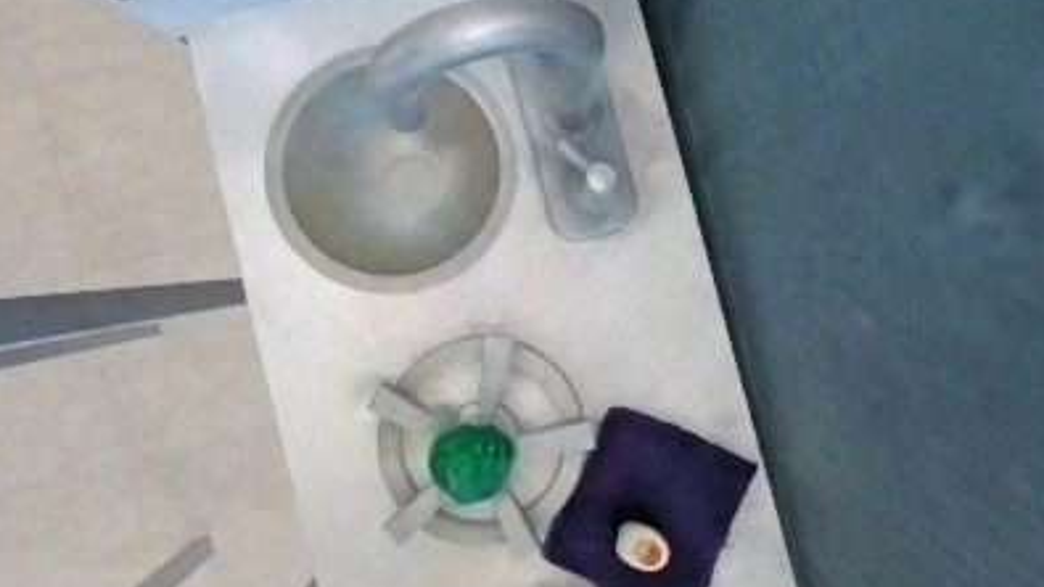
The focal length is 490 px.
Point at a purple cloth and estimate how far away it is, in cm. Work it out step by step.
Location: (654, 477)
Edges: (578, 481), (723, 545)
Size in the image = √((723 − 578)² + (545 − 481)²) = 158 px
Actual size ≈ 10.3 cm
Distance from the camera = focal length × actual size ÷ size in the image = 490 × 10.3 ÷ 158 = 31.9 cm
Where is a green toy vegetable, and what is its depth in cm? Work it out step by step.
Location: (469, 450)
Edges: (444, 432), (500, 489)
Size in the image = √((500 − 444)² + (489 − 432)²) = 80 px
Actual size ≈ 4.4 cm
Distance from the camera = focal length × actual size ÷ size in the image = 490 × 4.4 ÷ 80 = 26.9 cm
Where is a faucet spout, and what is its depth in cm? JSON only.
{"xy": [453, 40], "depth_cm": 16.1}
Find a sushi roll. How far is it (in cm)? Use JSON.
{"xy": [635, 548], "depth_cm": 28.3}
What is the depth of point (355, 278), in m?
0.317
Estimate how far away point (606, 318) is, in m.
0.322
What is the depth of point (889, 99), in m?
0.148
